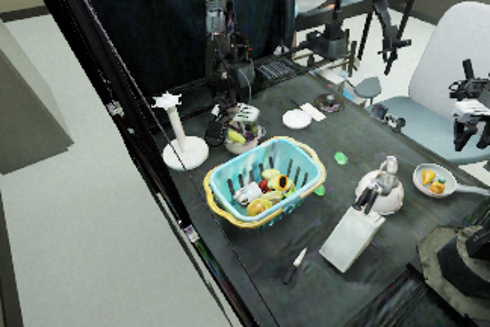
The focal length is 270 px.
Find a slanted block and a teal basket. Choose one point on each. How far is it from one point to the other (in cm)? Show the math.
Slanted block: pixel (342, 250), depth ≈ 58.3 cm
Teal basket: pixel (236, 167), depth ≈ 66.3 cm
Difference in the image plane ≈ 30.8 cm
Depth difference = 66.3 − 58.3 = 8.0 cm
Total distance = √(difference in the image plane² + depth difference²) = √(30.8² + 8.0²) = 31.8 cm
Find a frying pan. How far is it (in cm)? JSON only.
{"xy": [440, 170], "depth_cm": 79.3}
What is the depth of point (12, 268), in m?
1.339
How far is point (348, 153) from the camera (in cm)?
86.0
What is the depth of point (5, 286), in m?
1.217
